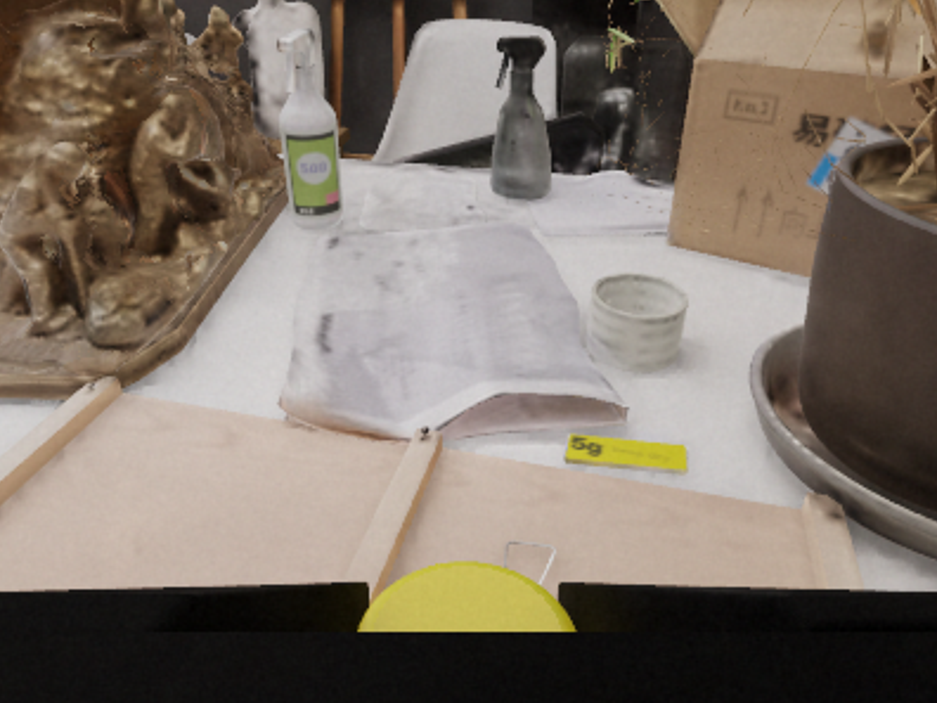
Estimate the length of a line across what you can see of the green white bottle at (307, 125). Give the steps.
True size: about 18.7 cm
Endpoints: (304, 68), (315, 229)
Size in pixels = sqrt((315 - 304)^2 + (229 - 68)^2) = 161 px
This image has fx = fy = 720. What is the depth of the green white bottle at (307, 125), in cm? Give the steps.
Depth = focal length * true size / size in pixels = 720 * 18.7 / 161 = 83.6 cm
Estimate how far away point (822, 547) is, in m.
0.43
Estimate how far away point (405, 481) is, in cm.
48.7
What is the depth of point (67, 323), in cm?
61.3
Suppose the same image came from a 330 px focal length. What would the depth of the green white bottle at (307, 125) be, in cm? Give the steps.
Depth = focal length * true size / size in pixels = 330 * 18.7 / 161 = 38.3 cm
